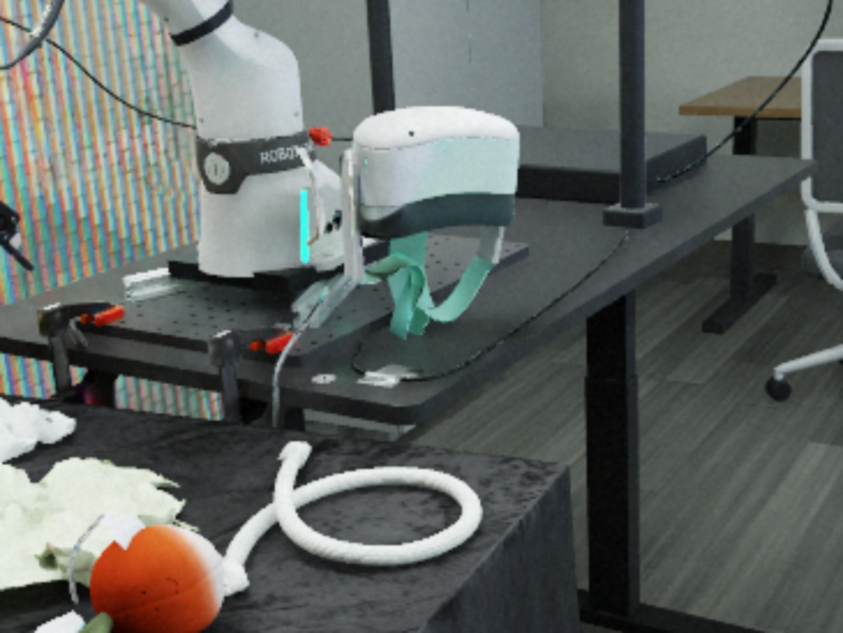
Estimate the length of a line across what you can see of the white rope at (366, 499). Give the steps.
Real size ≈ 16.1 cm
Edge pixels: (249, 520), (464, 482)
Size in the image = sqrt((464 - 249)^2 + (520 - 482)^2) = 218 px
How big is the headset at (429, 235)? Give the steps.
Real size ≈ 21.9 cm
Edge pixels: (429, 106), (429, 318)
Size in the image = 318 - 106 = 212 px
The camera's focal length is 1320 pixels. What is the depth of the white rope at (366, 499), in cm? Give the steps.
Depth = focal length * real size / size in the image = 1320 * 16.1 / 218 = 97.5 cm
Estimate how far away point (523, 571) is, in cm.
97.9
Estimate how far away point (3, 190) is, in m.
2.461
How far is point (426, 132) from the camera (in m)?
1.219
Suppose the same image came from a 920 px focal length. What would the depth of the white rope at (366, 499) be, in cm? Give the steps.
Depth = focal length * real size / size in the image = 920 * 16.1 / 218 = 67.9 cm
